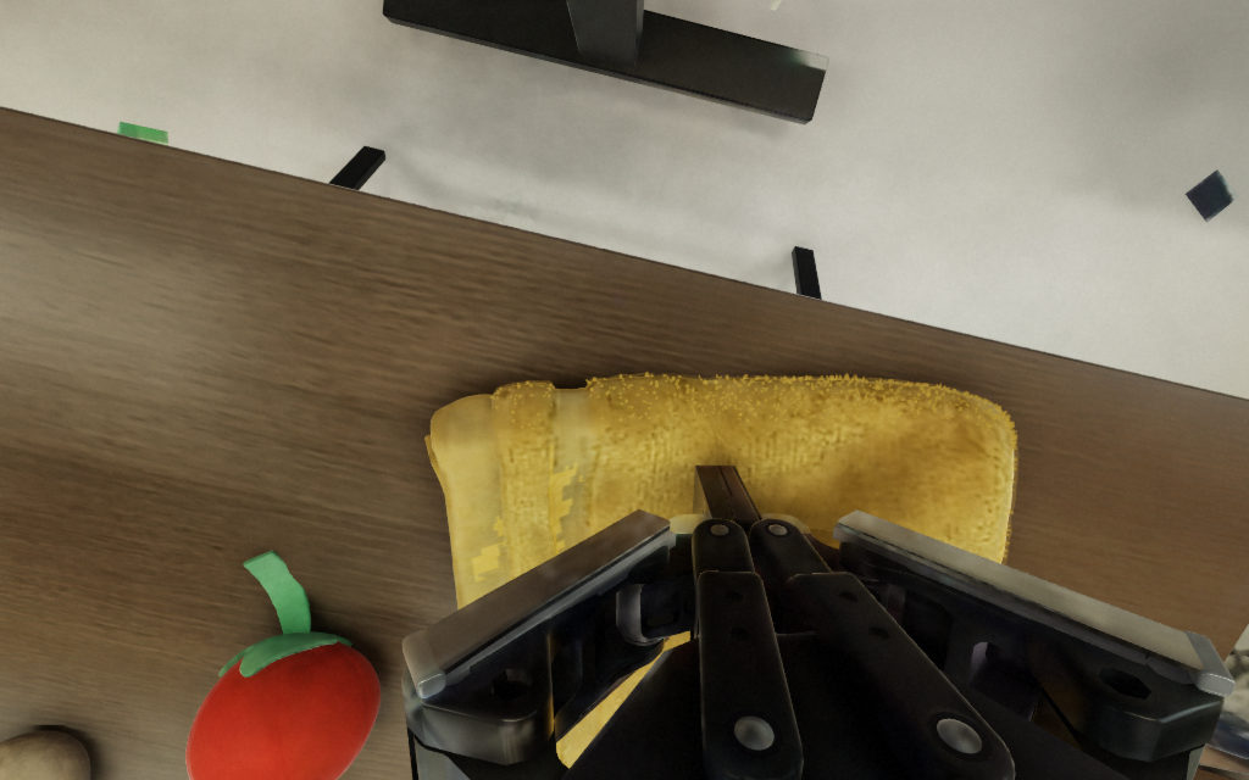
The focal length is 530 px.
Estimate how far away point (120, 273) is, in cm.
16.4
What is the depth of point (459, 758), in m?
0.076
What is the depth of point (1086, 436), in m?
0.182
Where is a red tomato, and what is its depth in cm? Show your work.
Position in the image: (318, 713)
Edges: (227, 663), (377, 711)
Span in the image = √((377 - 227)² + (711 - 663)²) = 157 px
Real span ≈ 5.2 cm
Distance from the camera = focal length · real span / span in the image = 530 · 5.2 / 157 = 17.6 cm
